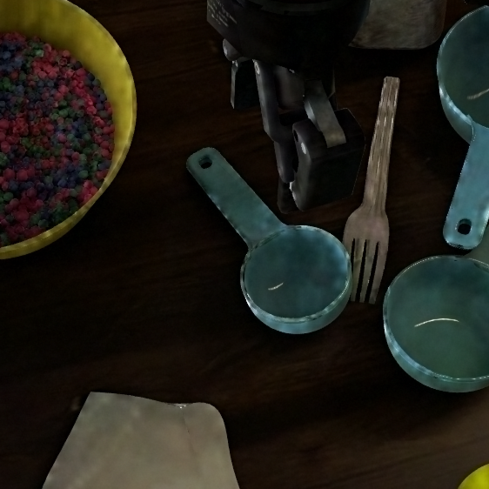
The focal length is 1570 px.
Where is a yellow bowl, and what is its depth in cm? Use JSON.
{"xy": [70, 34], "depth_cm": 92.2}
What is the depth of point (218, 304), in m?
0.899
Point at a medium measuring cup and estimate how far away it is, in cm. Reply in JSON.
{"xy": [430, 311], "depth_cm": 88.8}
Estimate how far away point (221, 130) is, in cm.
95.0
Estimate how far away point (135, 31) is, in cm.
98.2
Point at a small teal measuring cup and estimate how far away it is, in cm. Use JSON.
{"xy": [277, 271], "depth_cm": 90.1}
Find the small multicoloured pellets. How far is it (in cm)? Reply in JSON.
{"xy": [43, 54], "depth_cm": 93.1}
